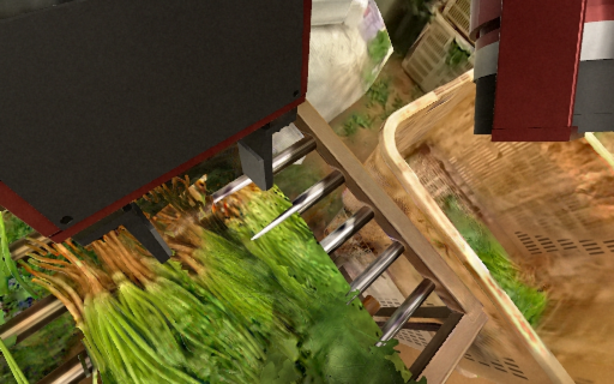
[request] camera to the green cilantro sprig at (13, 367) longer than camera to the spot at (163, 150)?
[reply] Yes.
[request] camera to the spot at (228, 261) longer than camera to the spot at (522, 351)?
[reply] No.
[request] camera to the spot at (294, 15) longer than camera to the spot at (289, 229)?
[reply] No.
